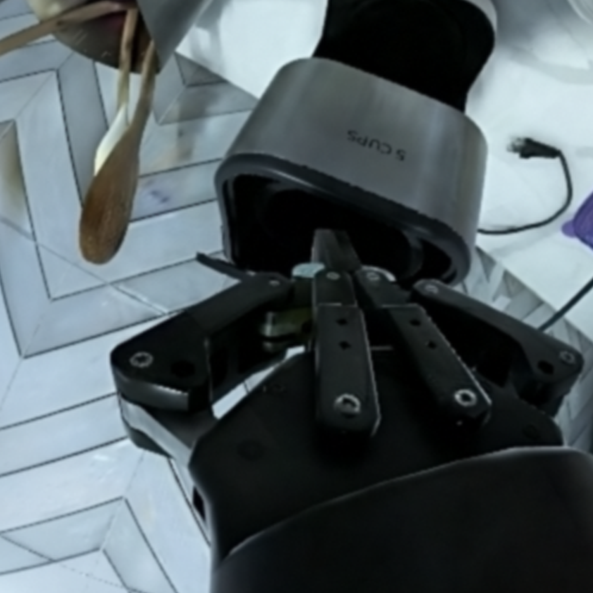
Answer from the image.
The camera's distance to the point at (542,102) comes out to 33.3cm.
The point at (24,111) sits 36.1cm from the camera.
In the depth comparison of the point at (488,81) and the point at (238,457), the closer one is the point at (238,457).
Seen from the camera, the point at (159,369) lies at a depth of 8.4cm.
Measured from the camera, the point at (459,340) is 12.8cm away.
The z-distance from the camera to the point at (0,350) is 33.4cm.
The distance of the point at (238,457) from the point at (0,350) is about 38.2cm.
